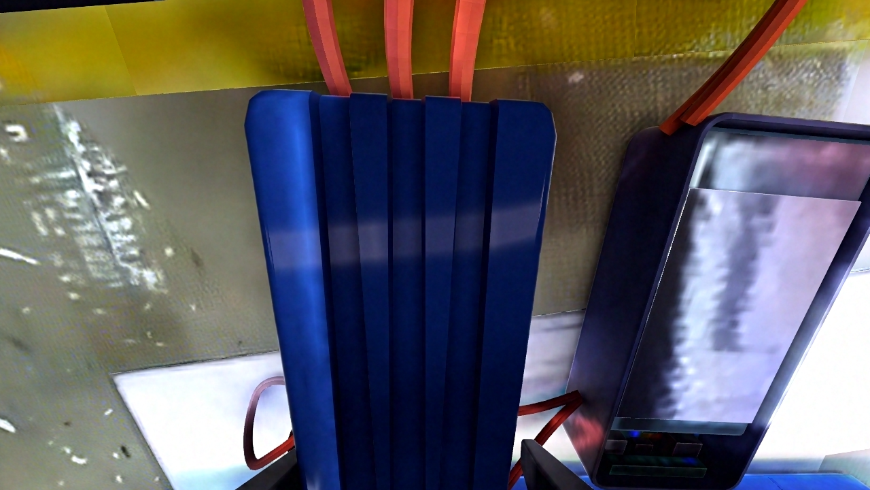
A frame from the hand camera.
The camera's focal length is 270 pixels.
Measure the sideways offset of the open black power bank at column 697, row 401 from the jaws.
(1) 108 mm to the left
(2) 108 mm to the right
2
how much further forward from the fingertips to the open black power bank at column 697, row 401
13 mm
What's the gripper-frame vertical offset between the gripper's line and the open black power bank at column 697, row 401?
7 mm up
